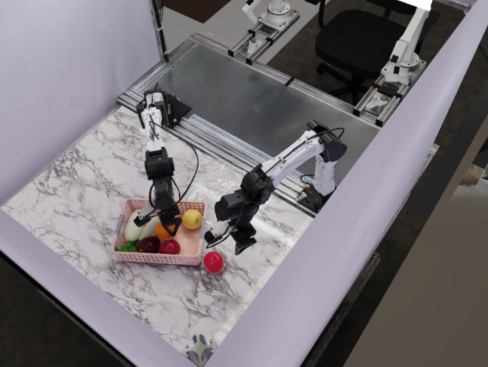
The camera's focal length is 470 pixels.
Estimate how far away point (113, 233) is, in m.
1.654
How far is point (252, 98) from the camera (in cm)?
201.0
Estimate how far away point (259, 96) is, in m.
2.016
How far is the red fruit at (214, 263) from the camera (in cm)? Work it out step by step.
True size ≈ 7.2 cm
Edges: (205, 254), (221, 270)
Apparent size = √((221 - 205)² + (270 - 254)²) = 23 px
Distance from the camera = focal length · true size / apparent size = 470 · 7.2 / 23 = 147.1 cm
